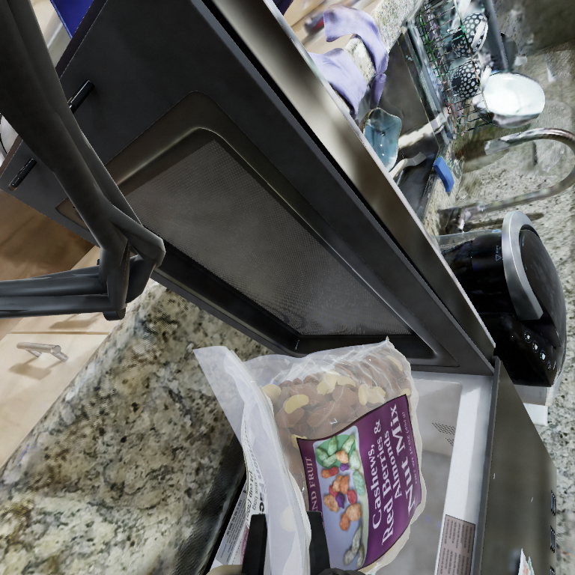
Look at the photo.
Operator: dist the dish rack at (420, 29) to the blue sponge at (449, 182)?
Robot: approx. 459 mm
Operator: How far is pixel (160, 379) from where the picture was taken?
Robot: approx. 399 mm
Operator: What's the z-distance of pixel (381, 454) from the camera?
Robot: approx. 190 mm
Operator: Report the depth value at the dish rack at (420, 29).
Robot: approx. 1083 mm
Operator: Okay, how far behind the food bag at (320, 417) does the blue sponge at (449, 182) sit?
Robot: approx. 966 mm
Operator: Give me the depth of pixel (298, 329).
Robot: approx. 425 mm
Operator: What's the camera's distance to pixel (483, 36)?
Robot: approx. 1036 mm
